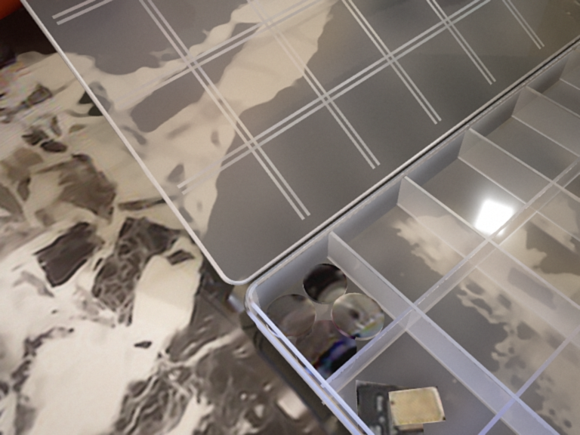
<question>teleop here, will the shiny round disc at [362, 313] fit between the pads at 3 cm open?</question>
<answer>yes</answer>
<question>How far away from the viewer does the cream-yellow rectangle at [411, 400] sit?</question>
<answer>about 13.8 cm</answer>
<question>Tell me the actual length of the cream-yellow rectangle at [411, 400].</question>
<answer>about 1.3 cm</answer>
